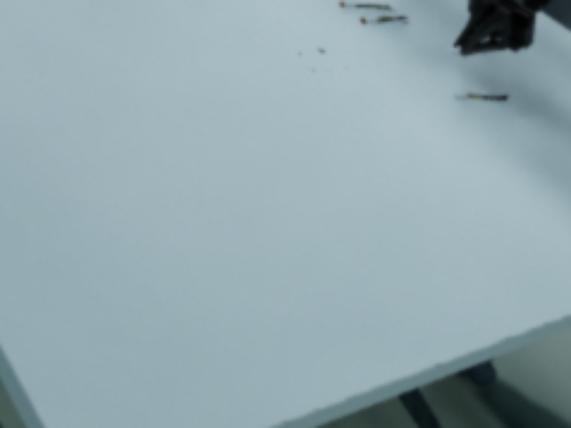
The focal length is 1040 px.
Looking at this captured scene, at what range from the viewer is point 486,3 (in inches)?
56.77

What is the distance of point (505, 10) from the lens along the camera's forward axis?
56.29 inches

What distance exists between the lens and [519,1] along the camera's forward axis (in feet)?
4.700

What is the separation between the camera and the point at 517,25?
143.9 cm

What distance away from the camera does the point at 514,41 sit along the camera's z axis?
145.9 centimetres
